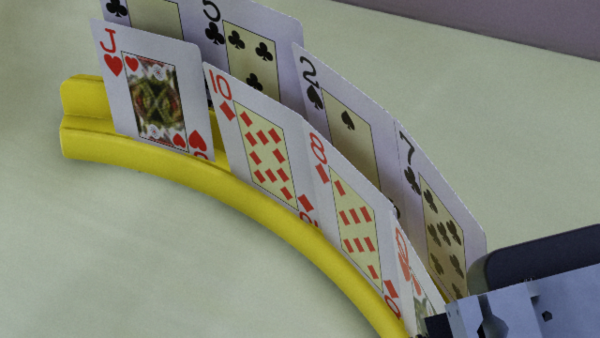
the yellow card rack at x=83, y=95 camera depth (cm):
47.9
the surface at x=285, y=42 depth estimate (cm):
37.9
range the yellow card rack at x=83, y=95 to the surface at x=285, y=42 (cm):
15.1
proximity winner the surface at x=502, y=271 vs the surface at x=300, y=333:
surface at x=502, y=271
range to the surface at x=190, y=330 (cm):
40.5
